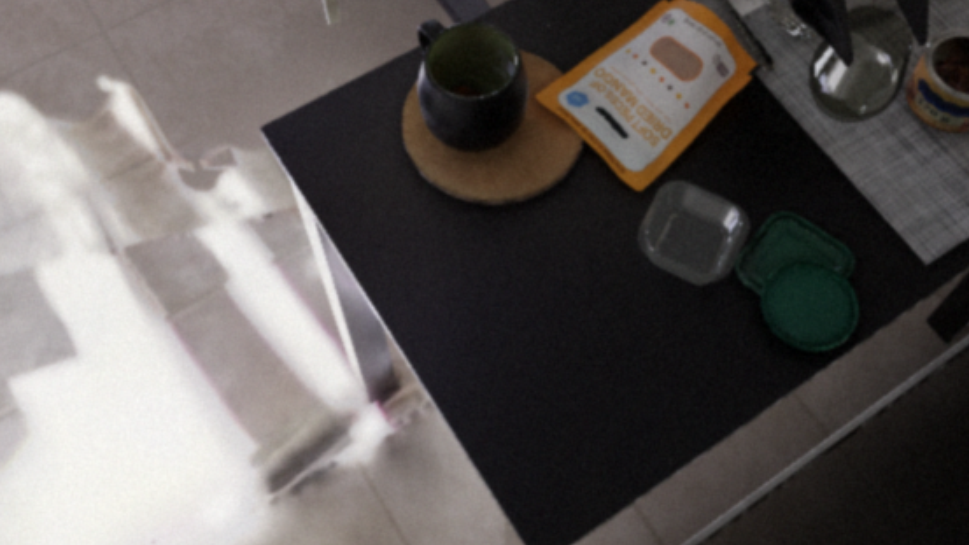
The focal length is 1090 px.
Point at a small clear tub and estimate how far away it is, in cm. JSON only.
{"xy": [673, 230], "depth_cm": 103.4}
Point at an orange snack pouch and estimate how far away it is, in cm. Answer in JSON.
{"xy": [666, 74], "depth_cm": 108.5}
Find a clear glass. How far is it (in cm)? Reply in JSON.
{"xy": [882, 81], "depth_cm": 100.8}
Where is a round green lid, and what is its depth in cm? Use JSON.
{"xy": [803, 297], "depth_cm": 99.0}
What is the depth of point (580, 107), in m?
1.090
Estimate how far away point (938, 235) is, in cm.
103.2
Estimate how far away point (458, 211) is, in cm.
104.6
